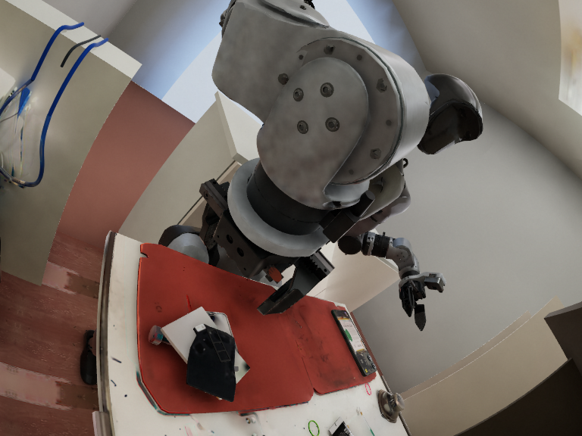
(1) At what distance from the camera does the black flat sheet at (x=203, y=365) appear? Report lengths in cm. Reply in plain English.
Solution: Close to 21.9 cm.
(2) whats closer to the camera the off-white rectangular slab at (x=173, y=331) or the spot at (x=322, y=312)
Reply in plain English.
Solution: The off-white rectangular slab at (x=173, y=331) sits closer.
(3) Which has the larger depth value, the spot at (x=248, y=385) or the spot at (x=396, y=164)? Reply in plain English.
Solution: The spot at (x=396, y=164) is more distant.
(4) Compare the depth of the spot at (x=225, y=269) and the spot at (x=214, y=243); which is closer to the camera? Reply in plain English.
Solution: Pretty sure it's the spot at (x=214, y=243).
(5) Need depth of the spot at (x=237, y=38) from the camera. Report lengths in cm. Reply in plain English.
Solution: Depth: 9.6 cm.
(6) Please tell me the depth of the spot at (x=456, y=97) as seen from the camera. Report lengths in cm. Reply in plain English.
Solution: I'd estimate 34.7 cm.
